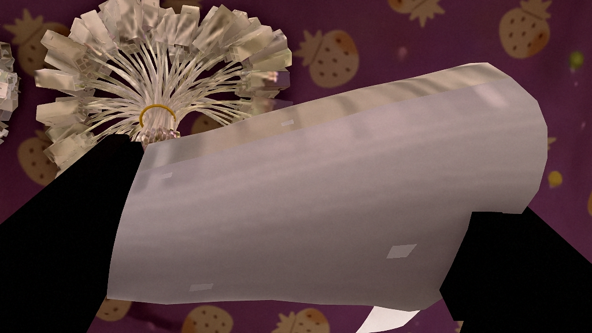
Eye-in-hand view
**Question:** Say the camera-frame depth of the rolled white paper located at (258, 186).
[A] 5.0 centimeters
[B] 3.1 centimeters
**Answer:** A

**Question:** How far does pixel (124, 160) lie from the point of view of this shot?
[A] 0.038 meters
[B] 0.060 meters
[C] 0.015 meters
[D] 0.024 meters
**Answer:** B

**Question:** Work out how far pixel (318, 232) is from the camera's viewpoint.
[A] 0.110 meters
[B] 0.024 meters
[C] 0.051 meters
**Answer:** C

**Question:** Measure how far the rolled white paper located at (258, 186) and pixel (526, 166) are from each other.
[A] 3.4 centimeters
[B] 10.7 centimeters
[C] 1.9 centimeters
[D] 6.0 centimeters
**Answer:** A

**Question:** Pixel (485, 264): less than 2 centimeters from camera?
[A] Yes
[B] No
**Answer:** B

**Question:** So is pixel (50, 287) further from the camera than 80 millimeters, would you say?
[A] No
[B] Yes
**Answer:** A

